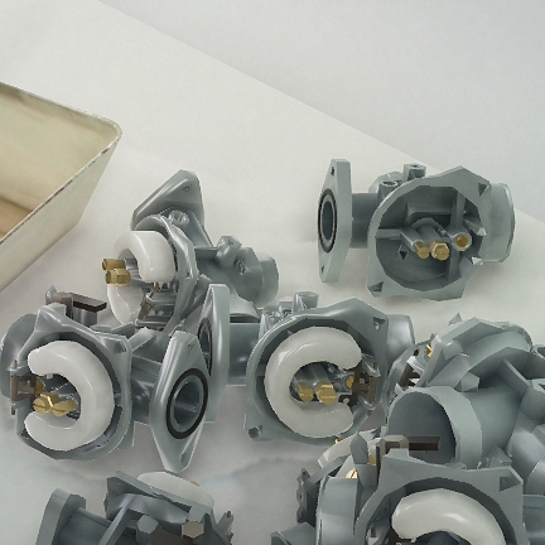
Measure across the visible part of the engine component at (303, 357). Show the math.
Physical size ≈ 5.9 cm
Opposite edges: (296, 441), (310, 290)
Apparent size = sqrt((310 - 296)^2 + (441 - 290)^2) = 152 px
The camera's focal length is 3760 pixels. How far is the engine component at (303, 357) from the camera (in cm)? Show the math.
Distance from the camera = focal length * physical size / apparent size = 3760 * 5.9 / 152 = 145.9 cm
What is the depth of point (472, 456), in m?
1.251
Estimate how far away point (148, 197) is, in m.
1.500
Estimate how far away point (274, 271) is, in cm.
149.1
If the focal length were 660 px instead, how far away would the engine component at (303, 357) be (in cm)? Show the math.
Distance from the camera = focal length * physical size / apparent size = 660 * 5.9 / 152 = 25.6 cm
